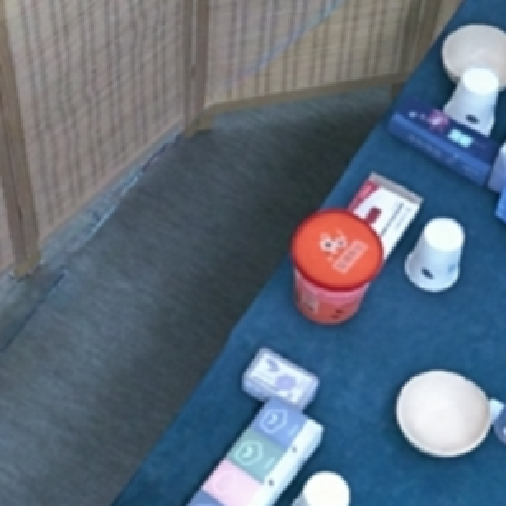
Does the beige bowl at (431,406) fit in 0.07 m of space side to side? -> no
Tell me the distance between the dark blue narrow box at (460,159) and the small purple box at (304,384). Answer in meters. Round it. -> 0.4
